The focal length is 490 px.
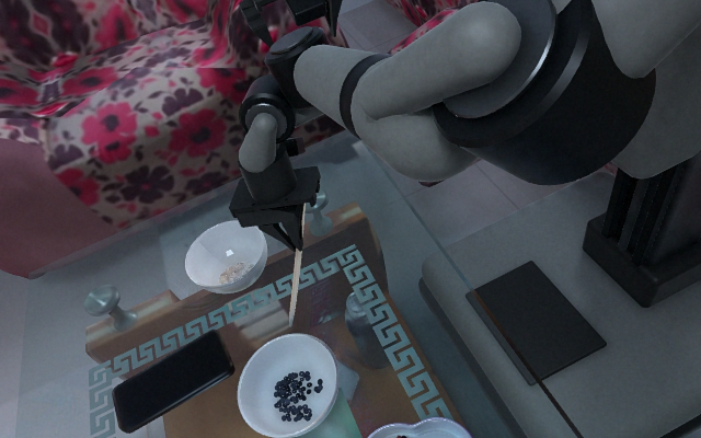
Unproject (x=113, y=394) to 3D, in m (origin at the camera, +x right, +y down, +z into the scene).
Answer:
(-0.314, 0.232, 0.642)

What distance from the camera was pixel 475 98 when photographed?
0.729 ft

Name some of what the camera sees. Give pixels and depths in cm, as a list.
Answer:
- wooden chopstick [296,263]: 61.9 cm
- black beans [294,382]: 58.8 cm
- black phone [209,349]: 65.6 cm
- white bowl [266,418]: 56.7 cm

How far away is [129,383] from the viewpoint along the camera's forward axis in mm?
647

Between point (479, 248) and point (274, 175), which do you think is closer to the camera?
point (274, 175)

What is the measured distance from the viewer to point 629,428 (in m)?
0.72

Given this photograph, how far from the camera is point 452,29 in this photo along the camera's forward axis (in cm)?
20.9

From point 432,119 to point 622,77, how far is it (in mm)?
93

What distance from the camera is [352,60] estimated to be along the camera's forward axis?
34.8 cm

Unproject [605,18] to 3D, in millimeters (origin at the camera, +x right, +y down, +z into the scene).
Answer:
(102, -80, 194)

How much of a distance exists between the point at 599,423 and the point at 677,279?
0.27 metres

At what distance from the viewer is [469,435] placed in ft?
1.64

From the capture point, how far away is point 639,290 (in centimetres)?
81.2

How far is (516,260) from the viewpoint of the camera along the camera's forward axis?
94.5cm

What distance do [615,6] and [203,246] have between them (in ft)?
2.15

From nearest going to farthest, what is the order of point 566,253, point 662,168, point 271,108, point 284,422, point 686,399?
point 271,108
point 662,168
point 284,422
point 686,399
point 566,253

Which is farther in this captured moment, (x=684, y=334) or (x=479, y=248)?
(x=479, y=248)

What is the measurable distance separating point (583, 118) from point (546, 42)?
3.6cm
